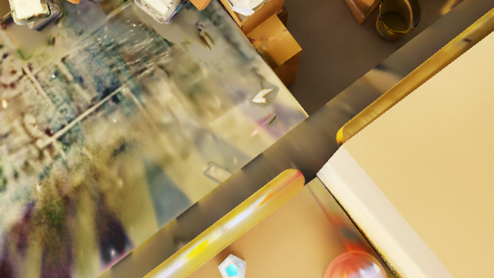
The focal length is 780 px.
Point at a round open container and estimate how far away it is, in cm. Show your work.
Position in the image: (409, 11)
Opposite edges: (376, 20), (419, 20)
Apparent size = 419 − 376 = 43 px
True size ≈ 21.4 cm
Depth = focal length × true size ÷ apparent size = 780 × 21.4 ÷ 43 = 388.2 cm
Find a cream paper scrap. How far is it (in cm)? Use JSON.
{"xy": [261, 100], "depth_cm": 325.6}
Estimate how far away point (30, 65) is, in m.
3.291
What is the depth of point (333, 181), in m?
2.568
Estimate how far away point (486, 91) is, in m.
1.985
